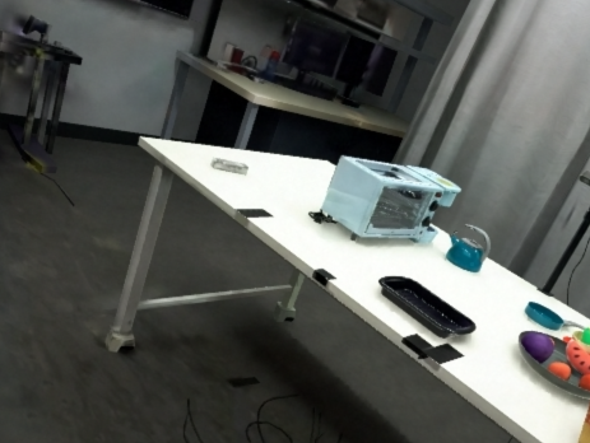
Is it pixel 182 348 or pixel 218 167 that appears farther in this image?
pixel 182 348

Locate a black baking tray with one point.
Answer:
(431, 306)

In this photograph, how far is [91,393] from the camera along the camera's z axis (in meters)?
1.846

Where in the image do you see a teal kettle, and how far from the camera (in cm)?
[464, 257], 178.6 cm

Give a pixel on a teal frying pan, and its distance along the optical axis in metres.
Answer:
(542, 311), 1.652 metres

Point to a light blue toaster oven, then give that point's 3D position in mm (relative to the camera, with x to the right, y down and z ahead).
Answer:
(357, 181), at (181, -113, 1659)

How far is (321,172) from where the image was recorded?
233.2 cm

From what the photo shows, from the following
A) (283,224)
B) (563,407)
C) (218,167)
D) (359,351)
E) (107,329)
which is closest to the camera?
(563,407)

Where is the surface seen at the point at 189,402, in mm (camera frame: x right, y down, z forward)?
(-353, 611, 1936)

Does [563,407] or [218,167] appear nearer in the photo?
[563,407]

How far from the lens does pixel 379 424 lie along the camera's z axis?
217.7 centimetres

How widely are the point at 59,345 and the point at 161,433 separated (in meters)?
0.507

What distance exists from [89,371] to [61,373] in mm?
87

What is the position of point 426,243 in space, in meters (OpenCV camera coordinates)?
(0.444, 0.076, 1.919)

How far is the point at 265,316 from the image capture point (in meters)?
2.677

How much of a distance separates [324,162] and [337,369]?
898 millimetres

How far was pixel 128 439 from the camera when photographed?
5.622ft

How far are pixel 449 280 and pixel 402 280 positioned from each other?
0.273 metres

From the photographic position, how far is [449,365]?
115.1 cm

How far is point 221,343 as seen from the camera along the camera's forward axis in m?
2.350

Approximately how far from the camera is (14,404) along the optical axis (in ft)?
5.615
